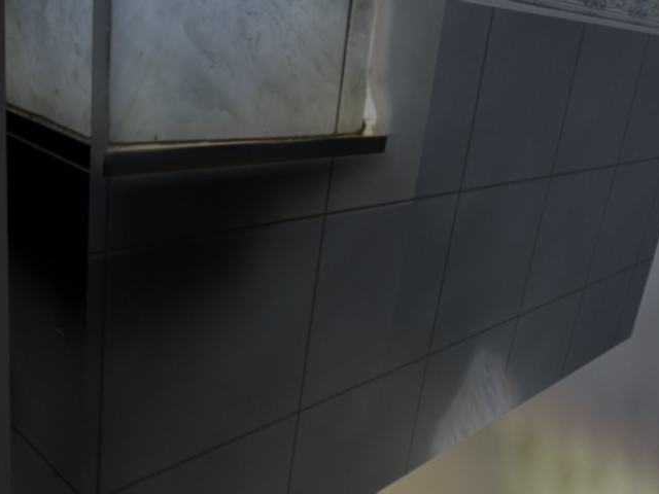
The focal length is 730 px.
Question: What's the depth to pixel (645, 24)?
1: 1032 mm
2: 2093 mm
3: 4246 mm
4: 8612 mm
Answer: 2: 2093 mm

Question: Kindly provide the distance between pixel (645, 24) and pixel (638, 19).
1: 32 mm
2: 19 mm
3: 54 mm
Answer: 3: 54 mm

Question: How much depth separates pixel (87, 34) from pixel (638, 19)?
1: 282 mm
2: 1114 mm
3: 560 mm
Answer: 2: 1114 mm

